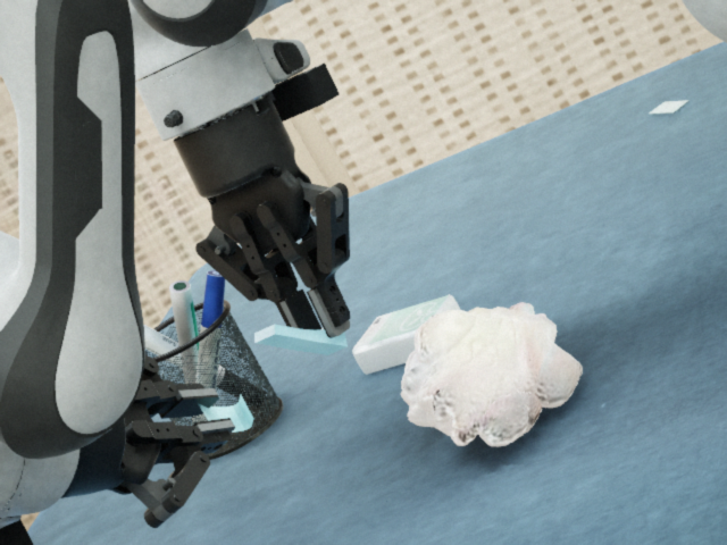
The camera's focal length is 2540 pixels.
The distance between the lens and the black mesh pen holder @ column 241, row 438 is 1.97 metres.
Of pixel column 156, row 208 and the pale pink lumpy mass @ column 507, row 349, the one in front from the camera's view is the pale pink lumpy mass @ column 507, row 349.
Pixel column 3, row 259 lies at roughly 1.31 metres from the camera.
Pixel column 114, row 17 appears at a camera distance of 1.26 metres.
